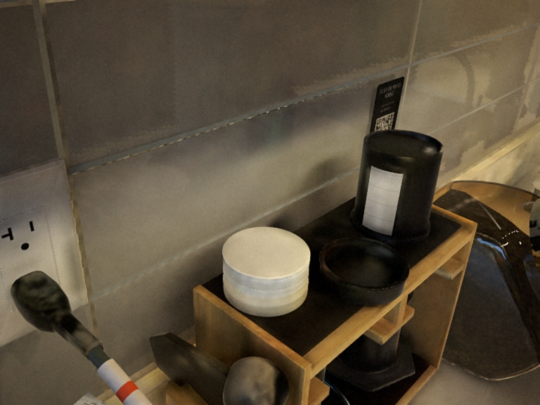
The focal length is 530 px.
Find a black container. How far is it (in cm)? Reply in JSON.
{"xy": [401, 174], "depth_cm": 44.0}
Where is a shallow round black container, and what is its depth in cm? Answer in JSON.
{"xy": [375, 277], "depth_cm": 42.6}
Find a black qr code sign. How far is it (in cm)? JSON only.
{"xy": [387, 92], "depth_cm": 56.3}
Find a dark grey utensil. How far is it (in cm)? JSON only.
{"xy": [195, 366], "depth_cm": 37.5}
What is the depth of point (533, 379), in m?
0.598
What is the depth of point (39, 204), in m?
0.319
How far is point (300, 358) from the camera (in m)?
0.346
